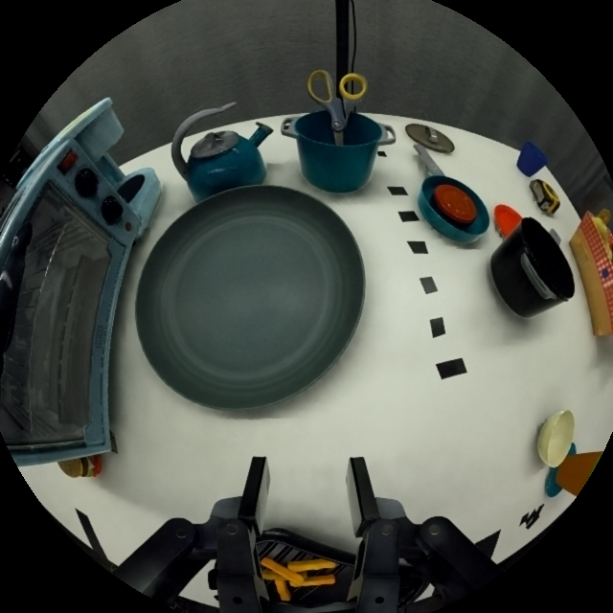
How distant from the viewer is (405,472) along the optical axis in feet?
0.574

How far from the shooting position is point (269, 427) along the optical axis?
0.199m

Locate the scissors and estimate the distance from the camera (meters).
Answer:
[329,105], 0.228 meters

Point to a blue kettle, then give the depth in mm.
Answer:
(250,167), 255 mm

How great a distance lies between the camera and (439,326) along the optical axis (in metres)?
0.221

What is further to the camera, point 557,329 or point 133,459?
point 557,329

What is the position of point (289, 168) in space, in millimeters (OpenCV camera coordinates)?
(-26, -212, 305)

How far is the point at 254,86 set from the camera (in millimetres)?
508

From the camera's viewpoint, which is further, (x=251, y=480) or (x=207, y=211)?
(x=207, y=211)

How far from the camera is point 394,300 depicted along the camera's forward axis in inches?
9.17

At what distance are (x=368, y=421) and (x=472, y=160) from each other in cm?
52.3

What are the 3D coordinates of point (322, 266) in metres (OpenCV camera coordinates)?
(0.017, -0.043, 0.243)

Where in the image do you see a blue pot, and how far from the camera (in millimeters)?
(344, 163), 229 millimeters

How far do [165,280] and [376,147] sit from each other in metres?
0.309

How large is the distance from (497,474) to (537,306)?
213 mm

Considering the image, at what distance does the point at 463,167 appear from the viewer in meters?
0.308

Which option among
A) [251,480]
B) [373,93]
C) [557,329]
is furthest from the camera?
[373,93]

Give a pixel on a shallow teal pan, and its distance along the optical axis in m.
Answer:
[436, 181], 0.272 m

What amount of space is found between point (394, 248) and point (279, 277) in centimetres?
14.0

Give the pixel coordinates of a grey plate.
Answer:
(238, 312)

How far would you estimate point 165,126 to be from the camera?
0.549 metres

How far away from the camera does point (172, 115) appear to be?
0.518m

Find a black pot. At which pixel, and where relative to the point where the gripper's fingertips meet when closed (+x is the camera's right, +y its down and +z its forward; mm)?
(534, 267), offset (236, -122, 52)
